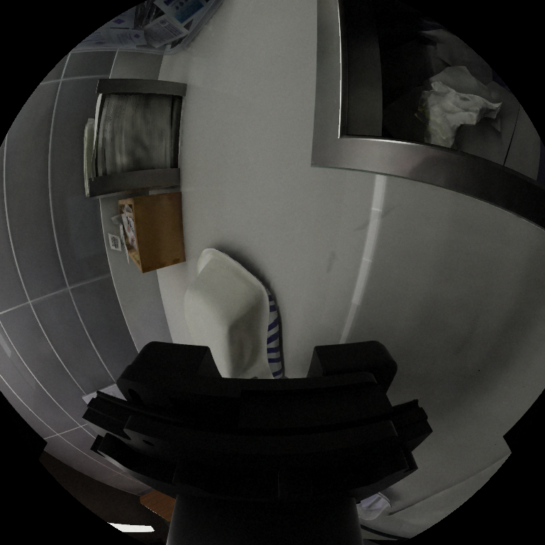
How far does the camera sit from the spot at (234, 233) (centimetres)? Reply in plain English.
Measured from the camera, the spot at (234, 233) is 16.5 centimetres away.

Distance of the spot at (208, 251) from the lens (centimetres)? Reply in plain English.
Looking through the camera, the spot at (208, 251) is about 18.7 centimetres away.

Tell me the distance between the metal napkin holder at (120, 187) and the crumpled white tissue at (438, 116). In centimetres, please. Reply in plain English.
The real-world distance between the metal napkin holder at (120, 187) and the crumpled white tissue at (438, 116) is approximately 34.9 centimetres.

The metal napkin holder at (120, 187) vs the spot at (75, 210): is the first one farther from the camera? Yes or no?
no

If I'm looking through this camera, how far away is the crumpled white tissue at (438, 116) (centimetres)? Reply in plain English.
Along the camera's viewing axis, the crumpled white tissue at (438, 116) is 12.1 centimetres out.

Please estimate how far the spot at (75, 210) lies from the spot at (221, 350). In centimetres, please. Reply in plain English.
The real-world distance between the spot at (75, 210) and the spot at (221, 350) is approximately 36.3 centimetres.

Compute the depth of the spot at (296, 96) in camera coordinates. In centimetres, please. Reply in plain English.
From where the picture was taken, the spot at (296, 96) is about 9.1 centimetres away.

